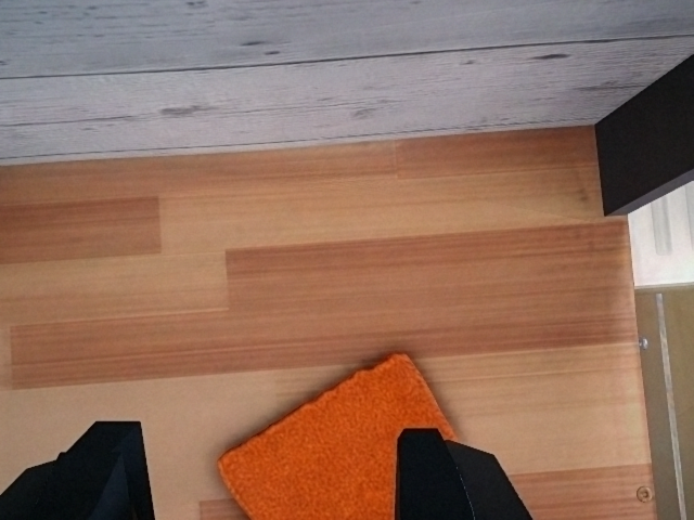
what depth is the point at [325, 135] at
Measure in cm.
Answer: 35.1cm
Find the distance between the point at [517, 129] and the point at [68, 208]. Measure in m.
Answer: 0.226m
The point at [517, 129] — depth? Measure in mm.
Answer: 374mm
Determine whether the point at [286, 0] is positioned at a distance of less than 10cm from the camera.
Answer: No
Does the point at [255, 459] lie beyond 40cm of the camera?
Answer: No
